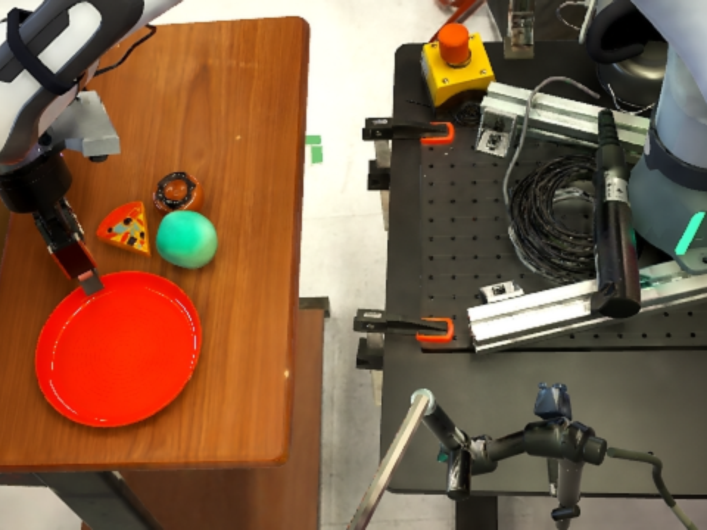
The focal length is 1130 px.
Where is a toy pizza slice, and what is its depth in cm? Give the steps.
Pixel: (127, 234)
Edge pixels: (122, 248), (137, 201)
Size in the image = sqrt((137 - 122)^2 + (248 - 201)^2) = 49 px
Real size: about 5.9 cm
Distance from the camera = focal length * real size / size in the image = 1130 * 5.9 / 49 = 136.1 cm
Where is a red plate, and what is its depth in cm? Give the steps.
Pixel: (127, 357)
Edge pixels: (40, 388), (196, 310)
Size in the image = sqrt((196 - 40)^2 + (388 - 310)^2) = 174 px
Real size: about 18.5 cm
Distance from the camera = focal length * real size / size in the image = 1130 * 18.5 / 174 = 120.1 cm
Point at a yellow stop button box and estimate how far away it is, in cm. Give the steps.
Pixel: (454, 72)
Edge pixels: (441, 28), (466, 103)
Size in the image = sqrt((466 - 441)^2 + (103 - 28)^2) = 79 px
Real size: about 10.0 cm
Distance from the camera = focal length * real size / size in the image = 1130 * 10.0 / 79 = 143.0 cm
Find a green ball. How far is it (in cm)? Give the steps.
Pixel: (198, 248)
Edge pixels: (157, 231), (217, 246)
Size in the image = sqrt((217 - 157)^2 + (246 - 231)^2) = 62 px
Real size: about 6.8 cm
Distance from the camera = focal length * real size / size in the image = 1130 * 6.8 / 62 = 123.9 cm
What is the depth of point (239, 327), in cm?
123.5
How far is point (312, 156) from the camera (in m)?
2.25
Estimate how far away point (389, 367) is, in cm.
124.1
